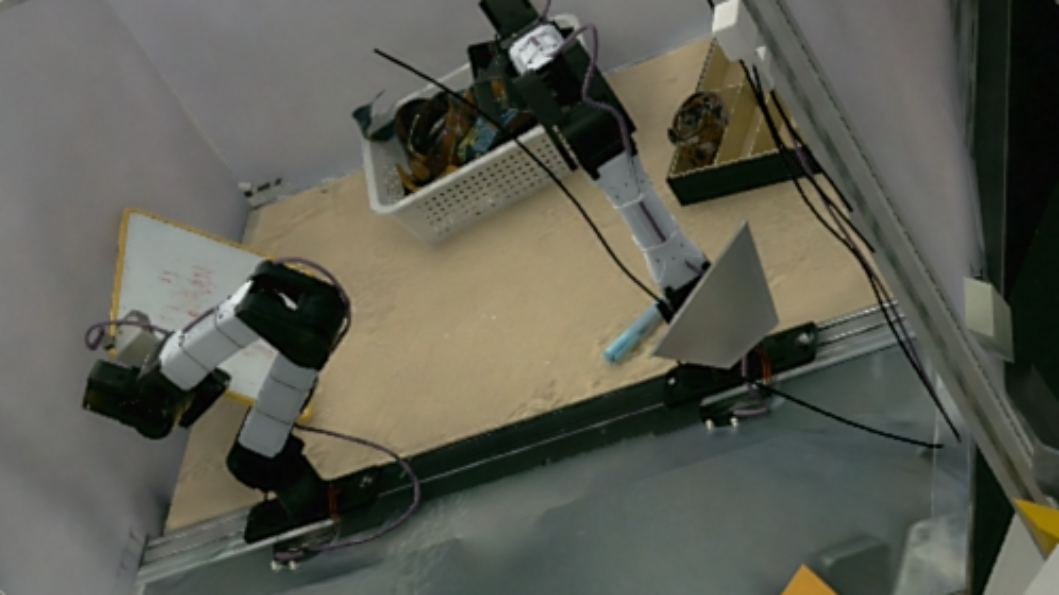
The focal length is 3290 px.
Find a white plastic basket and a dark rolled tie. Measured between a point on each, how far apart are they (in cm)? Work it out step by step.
White plastic basket: pixel (383, 181), depth ~ 458.5 cm
Dark rolled tie: pixel (704, 132), depth ~ 424.3 cm
Difference across the image ~ 40.1 cm
Depth difference = 458.5 - 424.3 = 34.2 cm
Distance = sqrt(difference across the image**2 + depth difference**2) = sqrt(40.1**2 + 34.2**2) = 52.7 cm
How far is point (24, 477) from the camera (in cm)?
420.4
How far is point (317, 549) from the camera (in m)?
4.17
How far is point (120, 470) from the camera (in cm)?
440.7
